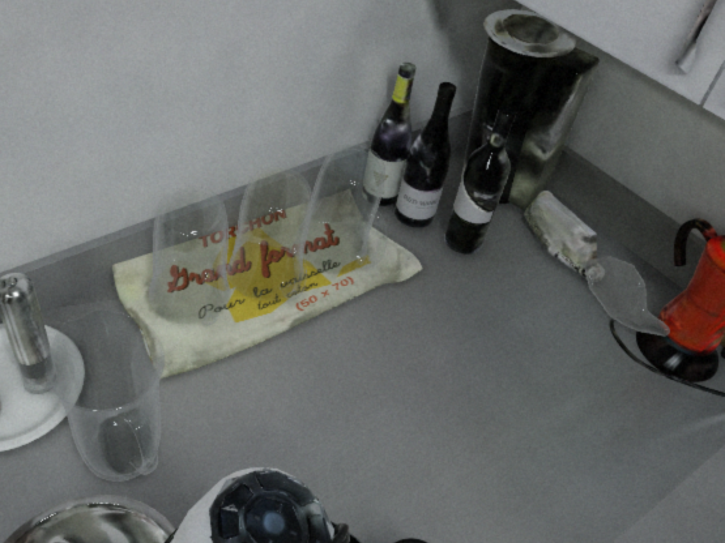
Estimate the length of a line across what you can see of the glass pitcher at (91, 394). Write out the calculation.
Physical size ~ 12.9 cm
Opposite edges: (53, 392), (159, 398)
Size in pixels = sqrt((159 - 53)**2 + (398 - 392)**2) = 106 px
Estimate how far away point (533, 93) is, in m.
1.302
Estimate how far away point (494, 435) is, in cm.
107.6
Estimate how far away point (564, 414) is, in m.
1.115
